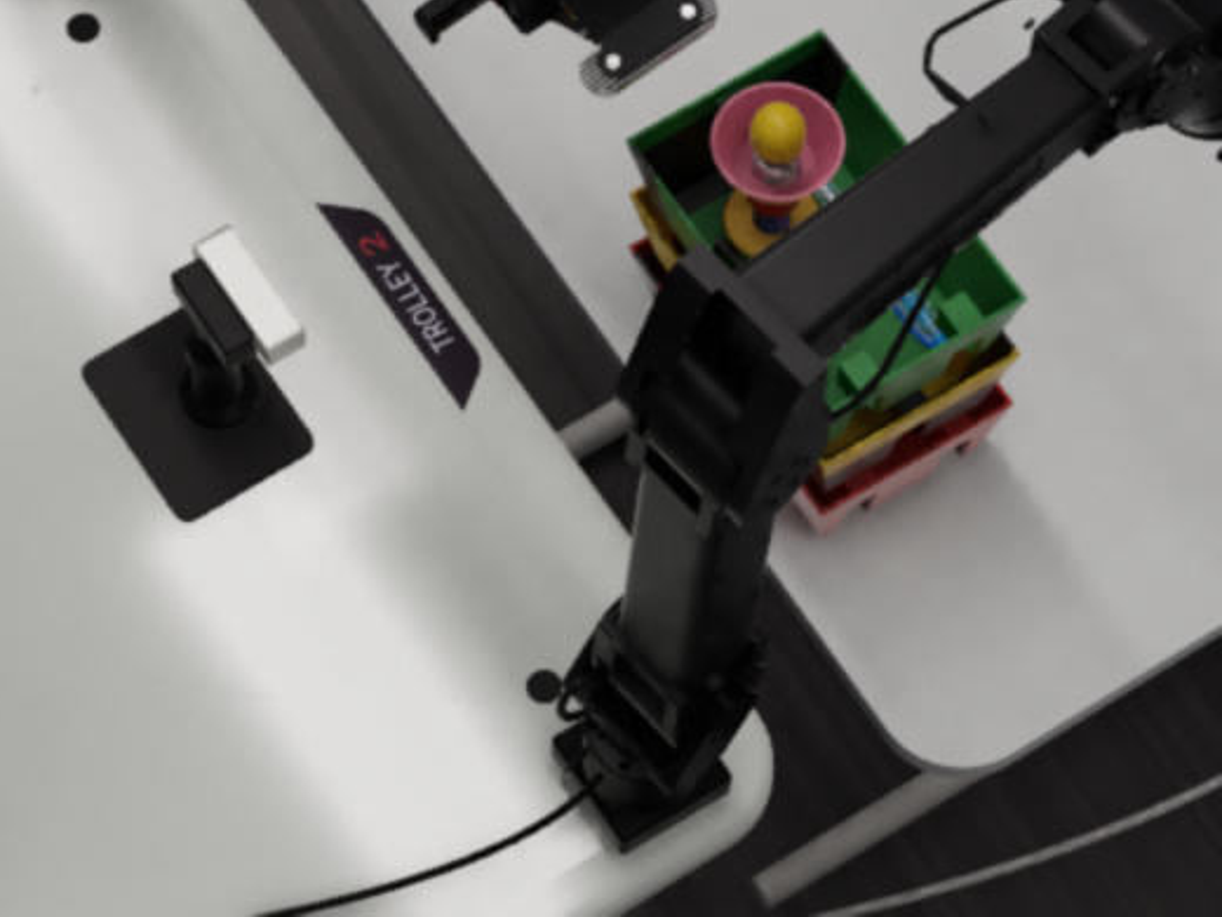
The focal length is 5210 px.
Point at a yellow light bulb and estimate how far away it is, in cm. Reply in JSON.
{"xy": [783, 128], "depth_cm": 267.0}
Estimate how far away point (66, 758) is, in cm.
268.2
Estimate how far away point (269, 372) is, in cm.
277.9
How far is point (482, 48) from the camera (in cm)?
297.6
